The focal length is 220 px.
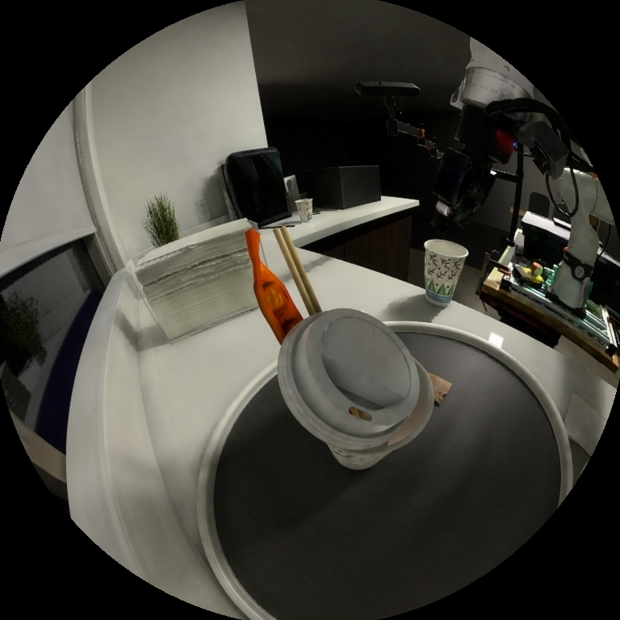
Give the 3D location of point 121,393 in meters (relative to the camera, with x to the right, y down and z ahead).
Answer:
(-0.283, 0.125, 0.225)

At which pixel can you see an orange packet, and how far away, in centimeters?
[277, 317], 13.1 centimeters

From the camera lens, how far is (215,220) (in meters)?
1.085

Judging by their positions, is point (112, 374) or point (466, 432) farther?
point (112, 374)

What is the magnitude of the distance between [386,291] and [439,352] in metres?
0.208

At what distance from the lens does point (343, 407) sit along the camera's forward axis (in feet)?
0.290

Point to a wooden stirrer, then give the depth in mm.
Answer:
[292,268], 147 mm

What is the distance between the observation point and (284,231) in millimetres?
146

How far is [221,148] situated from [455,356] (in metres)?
1.379

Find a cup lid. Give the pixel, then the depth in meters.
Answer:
[321,395], 0.091 meters

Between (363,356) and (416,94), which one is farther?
(416,94)

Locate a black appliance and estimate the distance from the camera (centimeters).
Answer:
(263, 178), 104.1 centimeters

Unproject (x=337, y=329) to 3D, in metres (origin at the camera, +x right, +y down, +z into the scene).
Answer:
(0.015, 0.011, 0.121)

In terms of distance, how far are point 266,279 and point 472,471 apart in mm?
269

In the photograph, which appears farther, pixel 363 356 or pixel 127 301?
pixel 127 301

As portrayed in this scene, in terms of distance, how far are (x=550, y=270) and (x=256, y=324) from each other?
0.947 m

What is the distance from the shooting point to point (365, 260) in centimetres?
128.3

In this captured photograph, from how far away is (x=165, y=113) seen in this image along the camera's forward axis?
0.621 metres

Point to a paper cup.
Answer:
(437,265)

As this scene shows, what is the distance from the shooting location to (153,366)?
1.168ft

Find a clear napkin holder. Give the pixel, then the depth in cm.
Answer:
[158,312], 35.6 cm

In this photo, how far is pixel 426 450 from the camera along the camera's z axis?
0.571ft

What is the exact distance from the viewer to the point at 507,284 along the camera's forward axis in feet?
1.609
